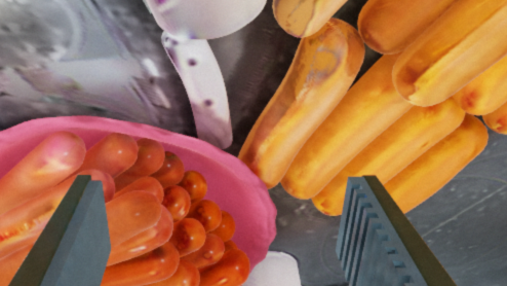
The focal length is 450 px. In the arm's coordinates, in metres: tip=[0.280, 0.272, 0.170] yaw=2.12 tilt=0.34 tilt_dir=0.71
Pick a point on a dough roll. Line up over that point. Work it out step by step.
Dough roll: pixel (444, 57)
Spot straight below the gripper: (209, 31)
Error right in the picture ≈ 0.102 m
Error up in the picture ≈ -0.015 m
Picture right, in the arm's axes = (cos(yaw), sin(yaw)) = (cos(2.12), sin(2.12)) = (-0.522, 0.853)
Picture up, in the arm's axes = (-sin(yaw), cos(yaw)) = (-0.853, -0.522)
Move = error right × picture right + error up × picture up = 0.102 × (-0.522, 0.853) + (-0.015) × (-0.853, -0.522) = (-0.040, 0.095) m
Target = tip + move = (0.280, 0.272) + (-0.040, 0.095) = (0.240, 0.367) m
Length of the move = √((-0.040)² + 0.095²) = 0.103 m
Already lined up (within 0.02 m)? 0.103 ≥ 0.02, so no
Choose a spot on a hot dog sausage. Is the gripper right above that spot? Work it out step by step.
Hot dog sausage: pixel (147, 210)
Spot straight below the gripper: (209, 31)
Error right in the picture ≈ -0.034 m
Error up in the picture ≈ -0.087 m
Picture right, in the arm's axes = (cos(yaw), sin(yaw)) = (cos(2.12), sin(2.12)) = (-0.522, 0.853)
Picture up, in the arm's axes = (-sin(yaw), cos(yaw)) = (-0.853, -0.522)
Move = error right × picture right + error up × picture up = -0.034 × (-0.522, 0.853) + (-0.087) × (-0.853, -0.522) = (0.092, 0.016) m
Target = tip + move = (0.280, 0.272) + (0.092, 0.016) = (0.372, 0.288) m
Length of the move = √(0.092² + 0.016²) = 0.093 m
Lined up (within 0.02 m)? 0.093 ≥ 0.02, so no
